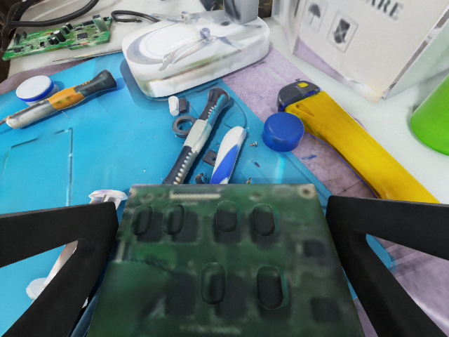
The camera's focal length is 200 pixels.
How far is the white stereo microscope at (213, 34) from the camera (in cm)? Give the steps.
Actual size ≈ 14.3 cm
Endpoints: (129, 66), (260, 18)
Size in pixels = √((260 - 129)² + (66 - 18)²) = 140 px
Depth = focal length · actual size / size in pixels = 200 · 14.3 / 140 = 20.4 cm
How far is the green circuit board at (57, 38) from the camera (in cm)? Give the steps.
Actual size ≈ 14.3 cm
Endpoints: (6, 50), (110, 26)
Size in pixels = √((110 - 6)² + (50 - 26)²) = 107 px
Depth = focal length · actual size / size in pixels = 200 · 14.3 / 107 = 26.7 cm
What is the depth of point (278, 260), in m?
0.066
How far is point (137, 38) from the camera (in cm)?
20.4
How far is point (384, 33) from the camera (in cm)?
14.7
